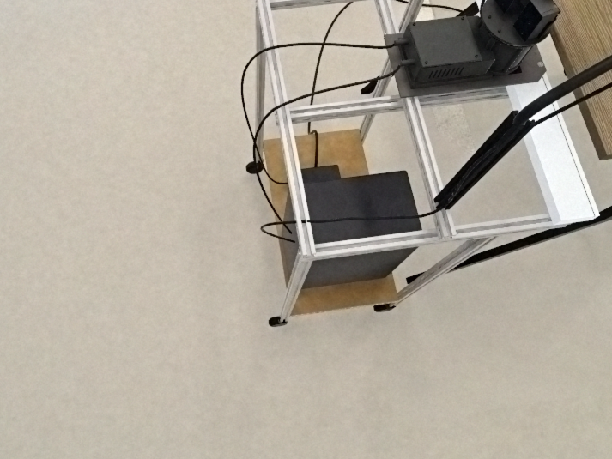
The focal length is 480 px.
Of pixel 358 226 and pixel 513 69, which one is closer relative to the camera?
pixel 513 69

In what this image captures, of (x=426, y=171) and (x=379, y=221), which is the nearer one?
(x=426, y=171)

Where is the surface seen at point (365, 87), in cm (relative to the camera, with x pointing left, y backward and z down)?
(-19.5, -164.3, -46.7)

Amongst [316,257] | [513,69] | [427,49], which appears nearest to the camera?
[316,257]

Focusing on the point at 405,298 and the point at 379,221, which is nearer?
the point at 379,221

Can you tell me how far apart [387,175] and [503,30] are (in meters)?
0.345

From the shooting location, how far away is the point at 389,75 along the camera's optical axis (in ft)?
2.588

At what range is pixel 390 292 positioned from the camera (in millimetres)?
1253

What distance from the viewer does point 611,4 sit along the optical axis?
0.896 metres

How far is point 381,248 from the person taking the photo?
740 mm

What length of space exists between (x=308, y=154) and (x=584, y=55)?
68.3cm

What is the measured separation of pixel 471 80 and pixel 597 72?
351 millimetres

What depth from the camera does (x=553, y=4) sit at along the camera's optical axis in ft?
2.368

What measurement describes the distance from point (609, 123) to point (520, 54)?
0.581 feet

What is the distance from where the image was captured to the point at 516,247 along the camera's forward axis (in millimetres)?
1223

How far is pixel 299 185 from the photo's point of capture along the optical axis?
0.739 m

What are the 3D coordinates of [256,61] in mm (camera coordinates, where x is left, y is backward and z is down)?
(104, -1023, -354)

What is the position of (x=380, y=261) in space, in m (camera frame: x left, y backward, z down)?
(-0.163, -1.078, 0.070)

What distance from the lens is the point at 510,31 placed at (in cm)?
76.0

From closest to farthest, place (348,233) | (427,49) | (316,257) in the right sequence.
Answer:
(316,257), (427,49), (348,233)

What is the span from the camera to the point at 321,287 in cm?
123.8

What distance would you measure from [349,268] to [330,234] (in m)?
0.161

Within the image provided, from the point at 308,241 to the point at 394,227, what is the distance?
0.320 m
